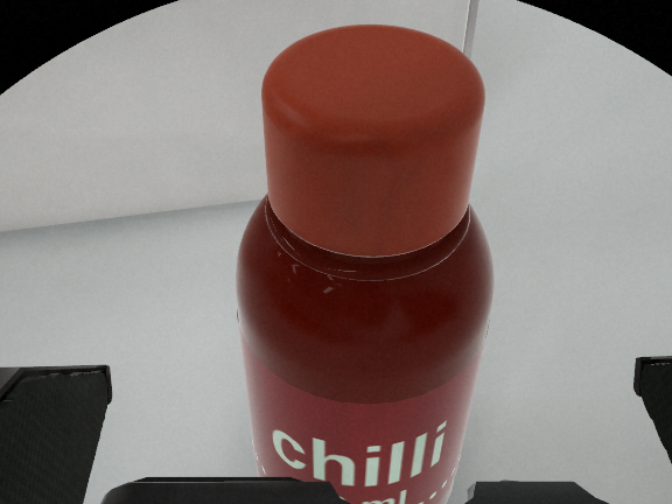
The camera is separated from the point at (401, 225) by 4.1 inches.
The point at (391, 48) lies at roughly 4.3 inches from the camera.
The point at (160, 205) is more remote from the camera than the point at (235, 21) by 1.4 inches.
The distance between the lens and the point at (270, 216) is 4.6 inches.
